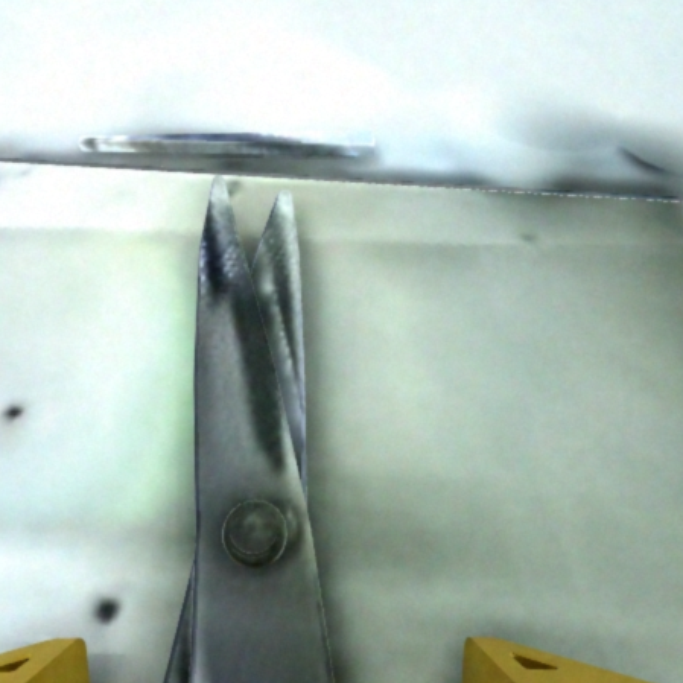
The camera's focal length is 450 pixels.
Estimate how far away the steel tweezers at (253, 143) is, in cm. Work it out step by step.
Real size ~ 11.7 cm
Endpoints: (79, 143), (374, 143)
Size in the image = 374 - 79 = 295 px
Distance = focal length * real size / size in the image = 450 * 11.7 / 295 = 17.8 cm
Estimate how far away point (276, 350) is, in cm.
11.6
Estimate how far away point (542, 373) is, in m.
0.122
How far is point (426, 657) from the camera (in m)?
0.086
